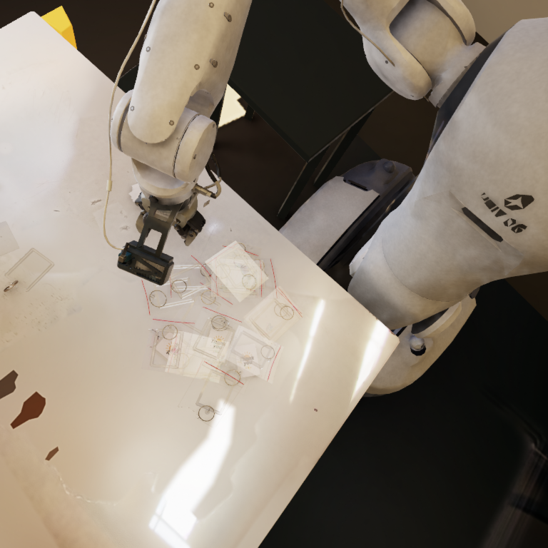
sensor-to-bagged keychain near <215, 326> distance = 756 mm.
dist pixel <408, 46> to the bagged keychain near <215, 326> = 500 mm.
pixel <526, 267>/pixel <307, 9> closer to camera = Pixel <526, 267>.
camera range to pixel <133, 124> = 470 mm.
